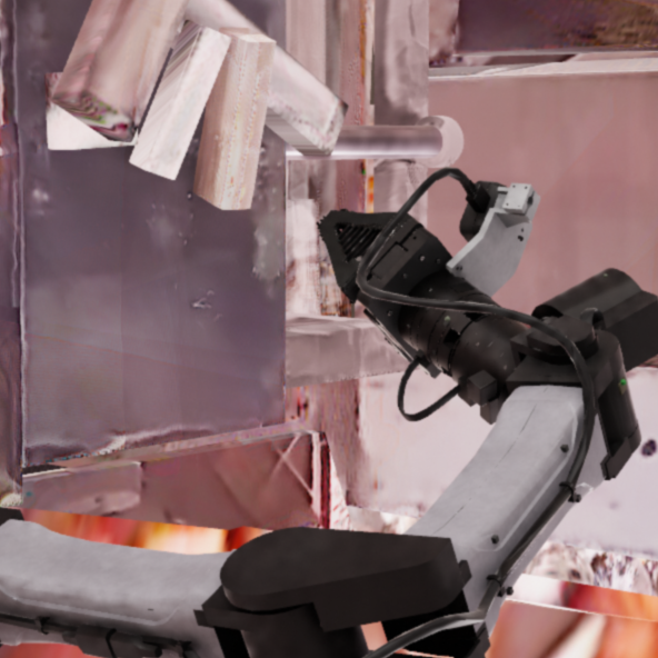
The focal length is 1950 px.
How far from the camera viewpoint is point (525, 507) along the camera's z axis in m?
1.075

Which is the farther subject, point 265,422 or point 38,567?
point 265,422

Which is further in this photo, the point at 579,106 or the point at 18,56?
the point at 579,106

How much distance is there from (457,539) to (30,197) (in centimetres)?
49.4

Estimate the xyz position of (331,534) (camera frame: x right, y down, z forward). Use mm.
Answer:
(1, 109, 1038)

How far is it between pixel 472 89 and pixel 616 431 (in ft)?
4.458

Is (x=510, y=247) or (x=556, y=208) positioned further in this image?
(x=556, y=208)

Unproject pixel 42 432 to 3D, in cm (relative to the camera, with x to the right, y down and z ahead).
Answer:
(-20.7, 7.5, 140.9)

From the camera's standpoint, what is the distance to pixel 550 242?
247.4 centimetres

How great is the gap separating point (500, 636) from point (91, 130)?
89.7 centimetres

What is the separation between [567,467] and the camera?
3.653 ft

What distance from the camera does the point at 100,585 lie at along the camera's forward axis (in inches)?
43.35

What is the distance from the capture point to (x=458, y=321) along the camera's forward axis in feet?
4.113

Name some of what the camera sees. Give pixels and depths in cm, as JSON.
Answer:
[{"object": "wooden offcut", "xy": [205, 47], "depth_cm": 143.0}, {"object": "wooden block", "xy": [117, 99], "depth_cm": 137.1}]

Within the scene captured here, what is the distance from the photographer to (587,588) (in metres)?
1.772

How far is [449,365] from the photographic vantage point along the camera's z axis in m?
1.257

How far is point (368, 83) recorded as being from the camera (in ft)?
6.832

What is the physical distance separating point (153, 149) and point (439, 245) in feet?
0.870
